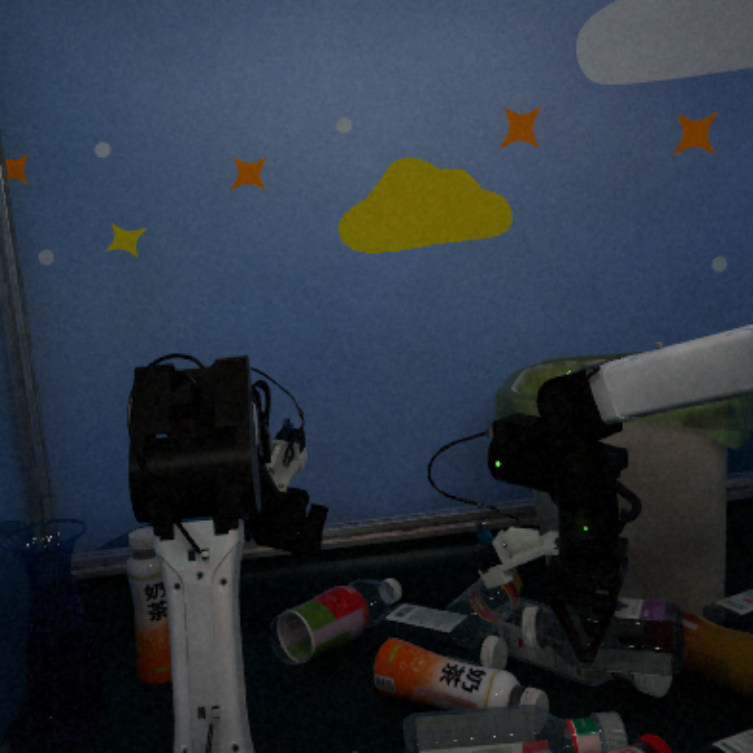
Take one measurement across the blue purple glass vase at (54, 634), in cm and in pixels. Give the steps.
Real size ≈ 23.6 cm
Edge pixels: (42, 521), (66, 742)
Apparent size = √((66 − 42)² + (742 − 521)²) = 222 px
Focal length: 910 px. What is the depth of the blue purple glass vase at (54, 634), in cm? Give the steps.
Distance from the camera = focal length × real size / apparent size = 910 × 23.6 / 222 = 96.7 cm
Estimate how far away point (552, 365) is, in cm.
126.2
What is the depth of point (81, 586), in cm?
135.9
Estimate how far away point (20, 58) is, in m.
1.317
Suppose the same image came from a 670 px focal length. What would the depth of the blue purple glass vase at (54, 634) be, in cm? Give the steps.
Distance from the camera = focal length × real size / apparent size = 670 × 23.6 / 222 = 71.2 cm
